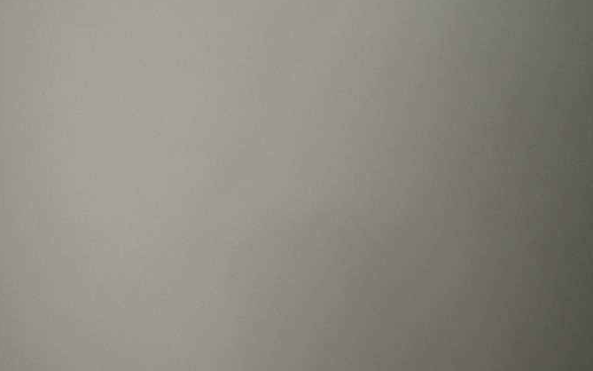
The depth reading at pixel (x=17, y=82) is 63 centimetres.
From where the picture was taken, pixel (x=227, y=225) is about 57 centimetres away.
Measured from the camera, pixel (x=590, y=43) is 63 centimetres away.
